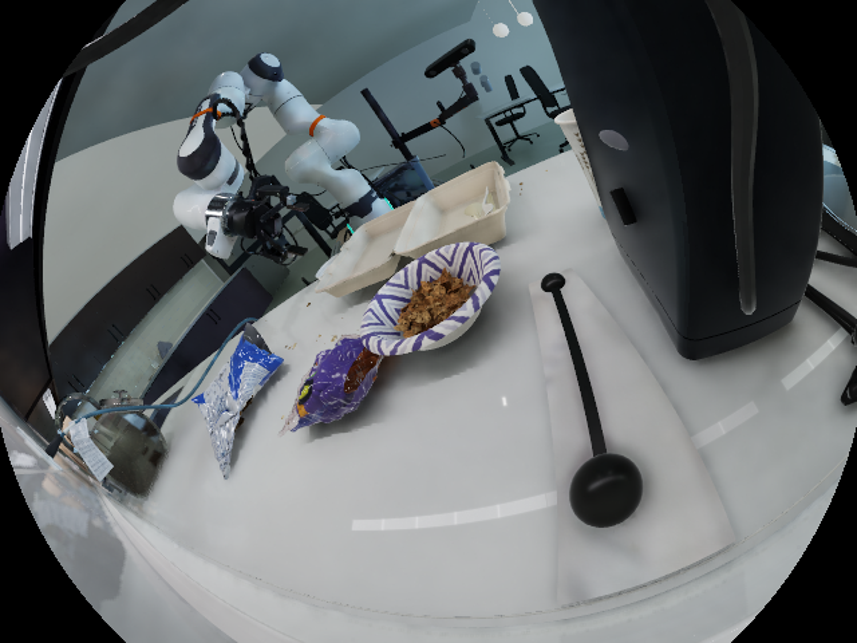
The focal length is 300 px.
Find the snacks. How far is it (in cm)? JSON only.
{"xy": [433, 291], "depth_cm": 29.7}
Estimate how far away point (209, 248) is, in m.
0.457
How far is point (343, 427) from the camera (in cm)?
25.7
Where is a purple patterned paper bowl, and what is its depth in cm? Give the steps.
Position in the image: (372, 334)
Edge pixels: (364, 344), (499, 259)
Size in the image = sqrt((499 - 364)^2 + (344 - 259)^2) = 160 px
Actual size: about 13.5 cm
Depth = focal length * actual size / size in the image = 300 * 13.5 / 160 = 25.3 cm
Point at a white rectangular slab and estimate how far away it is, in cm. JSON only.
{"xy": [675, 489], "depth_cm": 9.4}
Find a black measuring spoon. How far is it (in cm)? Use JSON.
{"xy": [619, 496], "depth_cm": 9.8}
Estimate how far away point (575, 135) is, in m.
0.205
